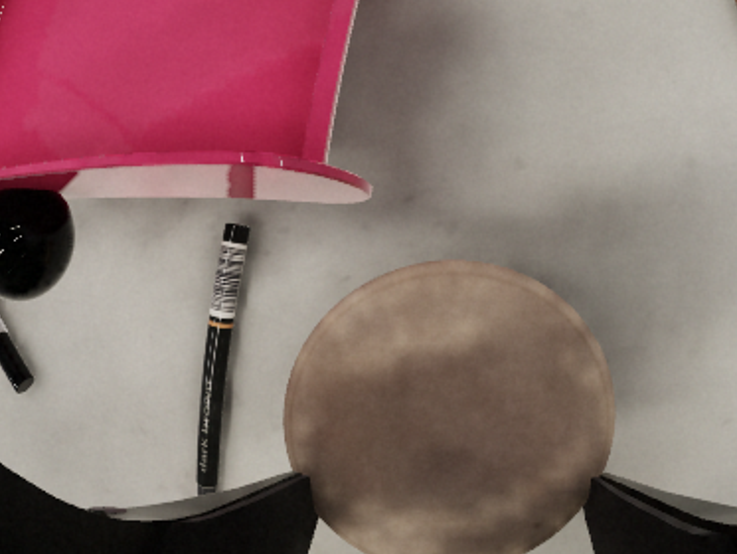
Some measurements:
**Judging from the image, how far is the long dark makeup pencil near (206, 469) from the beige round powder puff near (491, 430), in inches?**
5.3 inches

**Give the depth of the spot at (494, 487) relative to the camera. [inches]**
4.4 inches

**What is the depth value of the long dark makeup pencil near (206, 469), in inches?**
7.3 inches

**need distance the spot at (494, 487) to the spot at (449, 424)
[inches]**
0.9 inches

